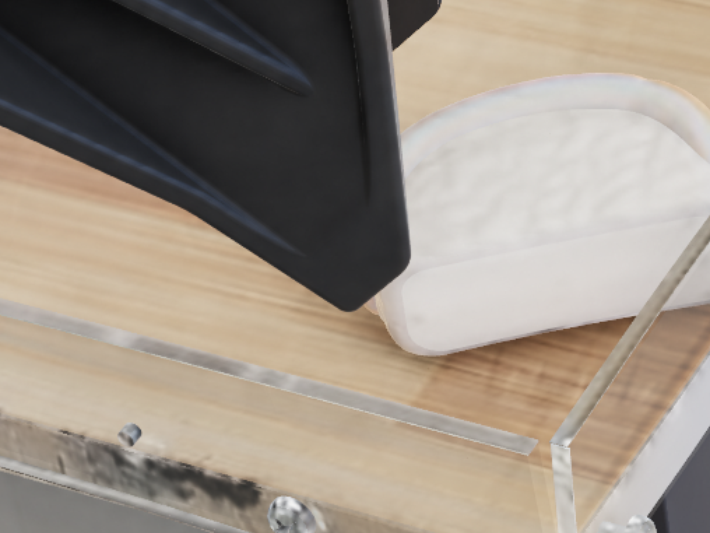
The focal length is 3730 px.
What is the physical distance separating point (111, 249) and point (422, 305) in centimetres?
6.4

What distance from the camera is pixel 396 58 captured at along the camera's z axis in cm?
60.2

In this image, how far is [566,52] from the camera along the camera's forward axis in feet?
1.957

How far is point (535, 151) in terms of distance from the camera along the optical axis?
0.533 m

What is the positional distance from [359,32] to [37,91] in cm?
4.1

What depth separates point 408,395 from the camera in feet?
1.759

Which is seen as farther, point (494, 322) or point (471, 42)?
point (471, 42)

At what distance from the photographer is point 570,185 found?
1.734ft

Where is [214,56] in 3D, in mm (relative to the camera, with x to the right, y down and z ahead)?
(-17, -26, 464)

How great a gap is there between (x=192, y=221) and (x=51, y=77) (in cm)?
11.3

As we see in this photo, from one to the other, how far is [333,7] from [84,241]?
127 millimetres

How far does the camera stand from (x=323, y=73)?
0.465 metres

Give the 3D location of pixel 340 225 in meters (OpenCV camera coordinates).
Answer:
(-0.002, -0.005, 0.479)

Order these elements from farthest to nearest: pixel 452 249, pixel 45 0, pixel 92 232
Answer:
pixel 92 232 > pixel 452 249 > pixel 45 0

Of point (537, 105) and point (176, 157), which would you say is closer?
point (176, 157)

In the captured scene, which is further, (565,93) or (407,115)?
(407,115)

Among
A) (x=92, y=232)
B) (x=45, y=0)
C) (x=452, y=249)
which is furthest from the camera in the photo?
(x=92, y=232)

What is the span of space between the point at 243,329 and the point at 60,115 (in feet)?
0.324

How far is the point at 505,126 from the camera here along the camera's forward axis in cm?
53.7

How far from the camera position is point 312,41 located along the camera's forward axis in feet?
1.515

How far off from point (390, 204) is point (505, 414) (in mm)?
63

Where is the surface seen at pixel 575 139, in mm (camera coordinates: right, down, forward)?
(31, -18, 534)

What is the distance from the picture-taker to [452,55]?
0.601 metres
